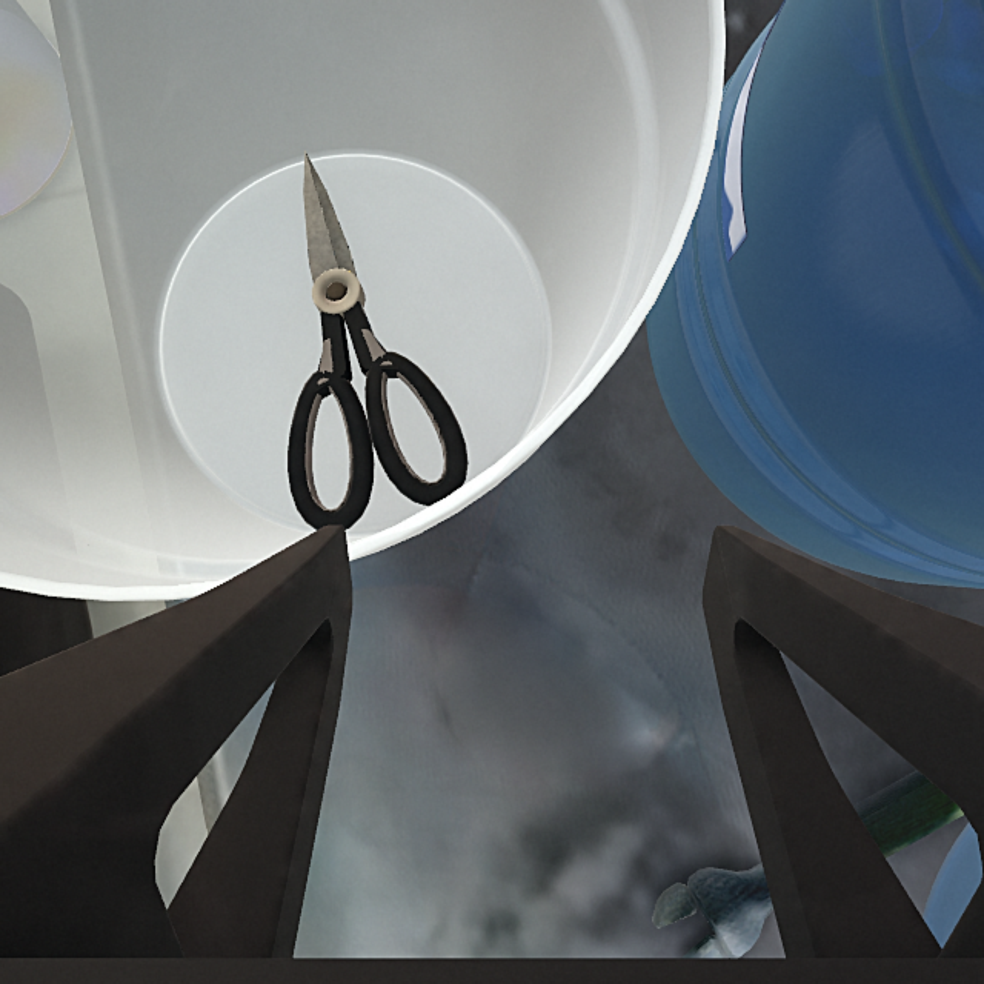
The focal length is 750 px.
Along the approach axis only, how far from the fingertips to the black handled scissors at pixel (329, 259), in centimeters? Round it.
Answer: The black handled scissors at pixel (329, 259) is 30cm ahead.
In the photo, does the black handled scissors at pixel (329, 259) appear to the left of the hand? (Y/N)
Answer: Y
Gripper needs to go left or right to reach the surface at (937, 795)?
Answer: Right, that's it.
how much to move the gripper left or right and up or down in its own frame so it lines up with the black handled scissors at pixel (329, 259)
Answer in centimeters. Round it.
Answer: In gripper coordinates, pointing the fingers straight at the black handled scissors at pixel (329, 259) calls for a shift of 9cm left and 3cm down.
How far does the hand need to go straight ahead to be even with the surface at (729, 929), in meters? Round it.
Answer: 0.11m forward.
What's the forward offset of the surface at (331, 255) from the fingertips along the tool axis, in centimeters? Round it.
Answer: Around 30cm to go.
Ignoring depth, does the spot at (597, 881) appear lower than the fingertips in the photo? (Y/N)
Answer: Y.
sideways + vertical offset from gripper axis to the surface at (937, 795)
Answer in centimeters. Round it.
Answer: Aligning the claw with the surface at (937, 795) in the end effector's frame takes 21cm right and 25cm down.
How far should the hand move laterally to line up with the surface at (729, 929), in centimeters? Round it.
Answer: 11cm right, roughly.
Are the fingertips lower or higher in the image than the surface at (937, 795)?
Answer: In the image, the fingertips appear higher than the surface at (937, 795).
